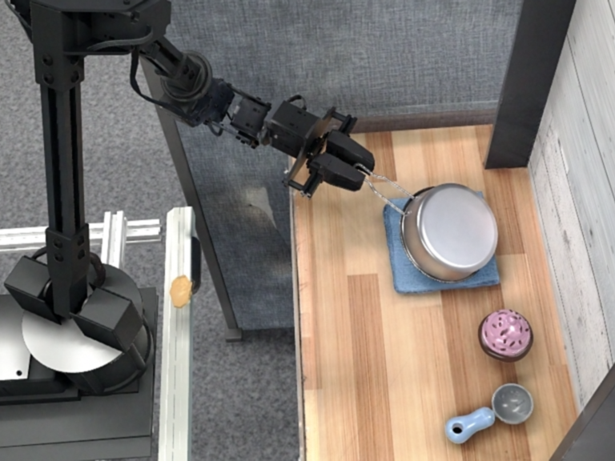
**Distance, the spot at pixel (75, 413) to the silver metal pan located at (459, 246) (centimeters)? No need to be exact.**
About 39 centimeters apart.

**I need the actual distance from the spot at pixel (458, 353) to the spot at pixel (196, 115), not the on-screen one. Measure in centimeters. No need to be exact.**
~33 centimeters

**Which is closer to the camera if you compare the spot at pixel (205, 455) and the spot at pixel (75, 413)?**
The spot at pixel (75, 413) is nearer.

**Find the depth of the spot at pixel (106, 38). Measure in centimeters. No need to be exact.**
Depth: 60 centimeters.

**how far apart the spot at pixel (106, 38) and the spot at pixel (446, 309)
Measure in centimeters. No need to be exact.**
~43 centimeters

